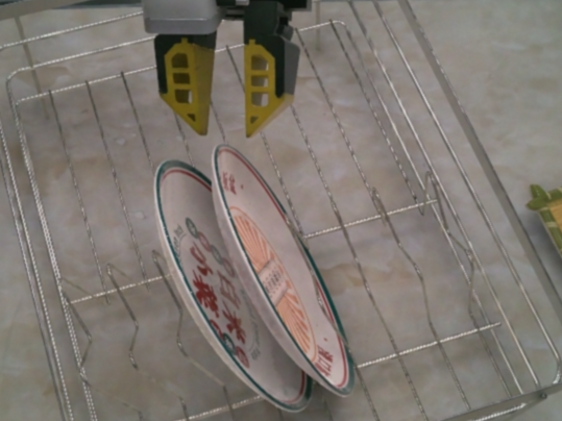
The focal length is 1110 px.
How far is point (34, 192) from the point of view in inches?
31.20

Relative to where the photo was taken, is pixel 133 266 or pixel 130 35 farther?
pixel 130 35

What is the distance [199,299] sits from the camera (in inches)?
26.43

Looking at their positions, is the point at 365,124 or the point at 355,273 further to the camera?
the point at 365,124

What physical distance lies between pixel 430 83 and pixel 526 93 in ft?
0.258

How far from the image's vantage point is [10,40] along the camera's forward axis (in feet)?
3.093

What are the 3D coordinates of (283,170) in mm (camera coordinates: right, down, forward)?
(2, -32, 872)

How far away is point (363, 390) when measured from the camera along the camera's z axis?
2.535ft

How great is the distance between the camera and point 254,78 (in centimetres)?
69.2

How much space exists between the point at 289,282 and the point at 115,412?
15.0 centimetres

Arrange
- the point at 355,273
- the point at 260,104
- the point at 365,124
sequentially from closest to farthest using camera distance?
the point at 260,104 < the point at 355,273 < the point at 365,124

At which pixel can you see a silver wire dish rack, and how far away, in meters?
[536, 396], 0.657 meters

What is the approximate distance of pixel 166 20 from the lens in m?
0.616

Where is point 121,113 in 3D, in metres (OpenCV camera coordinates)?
(-0.130, -0.080, 0.901)

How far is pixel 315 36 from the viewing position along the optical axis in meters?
0.946

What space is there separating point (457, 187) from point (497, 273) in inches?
3.16

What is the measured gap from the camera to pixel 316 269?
79.6 cm

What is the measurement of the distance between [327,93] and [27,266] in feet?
1.066
